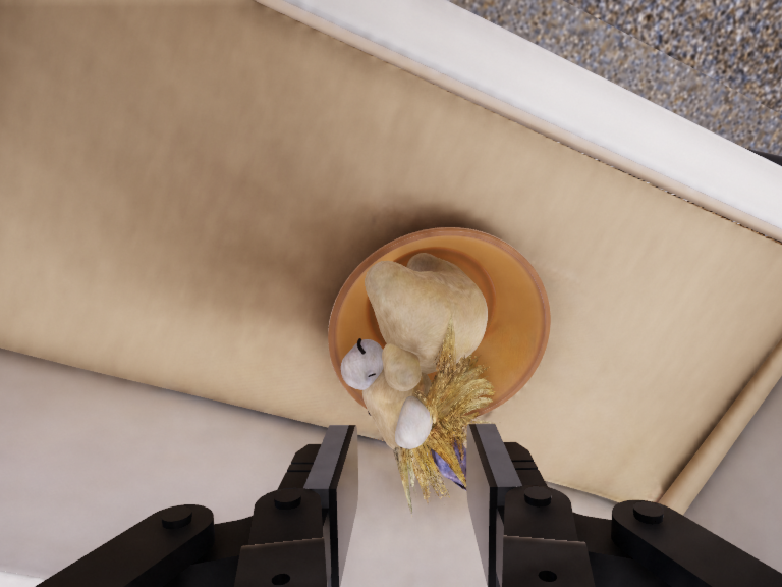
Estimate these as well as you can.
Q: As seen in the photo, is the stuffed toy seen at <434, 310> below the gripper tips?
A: No.
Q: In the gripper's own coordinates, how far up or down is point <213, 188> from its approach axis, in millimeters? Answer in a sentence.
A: The gripper's vertical error to point <213, 188>, expressed in its own frame, is 71 mm up.
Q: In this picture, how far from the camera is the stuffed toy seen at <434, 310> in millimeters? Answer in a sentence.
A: From where the picture was taken, the stuffed toy is about 183 mm away.
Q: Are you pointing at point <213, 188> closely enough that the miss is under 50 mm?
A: no
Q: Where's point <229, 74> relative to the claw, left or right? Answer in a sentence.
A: Relative to the end effector, point <229, 74> falls on the left.
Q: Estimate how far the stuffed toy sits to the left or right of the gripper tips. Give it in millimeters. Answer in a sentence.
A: I need to move sideways to line up with the stuffed toy, and the move is 7 mm right.
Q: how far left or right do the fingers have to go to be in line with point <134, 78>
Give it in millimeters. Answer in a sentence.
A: The TCP must translate sideways to align with point <134, 78>, by 88 mm left.
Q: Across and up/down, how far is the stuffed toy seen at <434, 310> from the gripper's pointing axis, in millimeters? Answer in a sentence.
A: To line the gripper up with the stuffed toy seen at <434, 310> in its own frame, it should move 7 mm right and 33 mm up.
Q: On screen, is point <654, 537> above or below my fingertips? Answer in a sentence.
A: Point <654, 537> appears below the fingertips in the 2D image.
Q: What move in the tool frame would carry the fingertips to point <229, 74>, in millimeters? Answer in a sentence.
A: In the tool frame, the offset from the fingertips to point <229, 74> is 59 mm left, 107 mm up and 64 mm forward.
